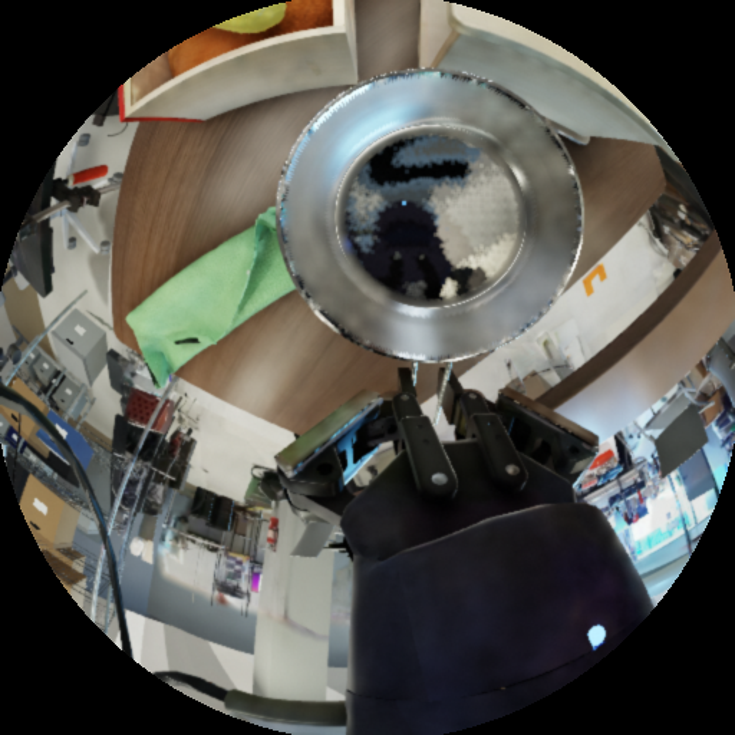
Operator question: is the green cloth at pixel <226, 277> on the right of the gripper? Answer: no
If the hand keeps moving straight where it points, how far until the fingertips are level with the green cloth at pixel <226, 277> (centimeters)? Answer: ~5.7 centimeters
